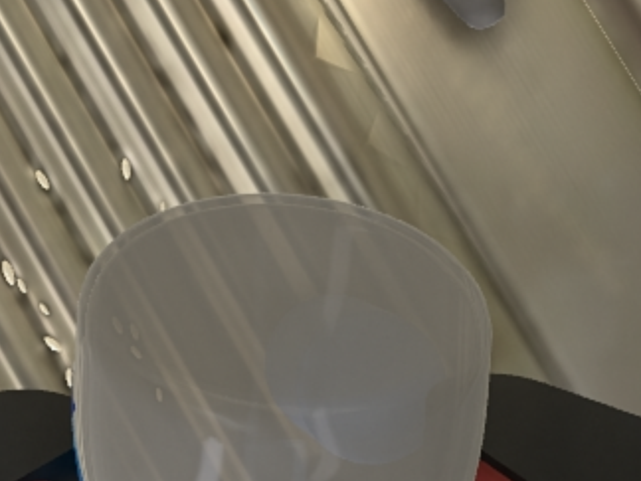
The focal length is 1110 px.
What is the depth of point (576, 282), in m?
0.337
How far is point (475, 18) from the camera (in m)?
0.328
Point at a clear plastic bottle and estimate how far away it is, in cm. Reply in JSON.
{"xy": [343, 416], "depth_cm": 13.1}
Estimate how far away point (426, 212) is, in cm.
34.0
